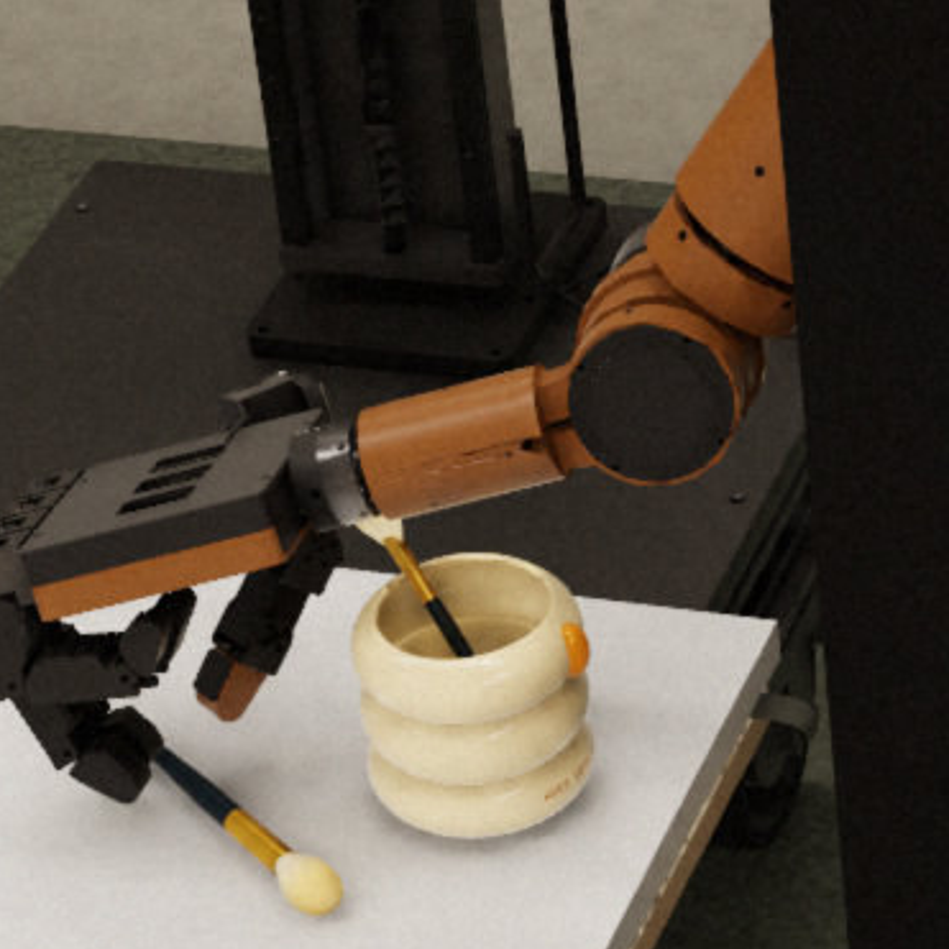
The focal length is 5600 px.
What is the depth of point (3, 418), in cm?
332.0
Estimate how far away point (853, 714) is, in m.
1.06
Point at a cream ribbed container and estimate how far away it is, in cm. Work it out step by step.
Pixel: (438, 740)
Endpoints: (456, 555), (498, 836)
Size in the image = √((498 − 456)² + (836 − 555)²) = 284 px
Actual size ≈ 13.5 cm
Depth = focal length × actual size ÷ size in the image = 5600 × 13.5 ÷ 284 = 266.2 cm
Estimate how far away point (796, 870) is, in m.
3.54
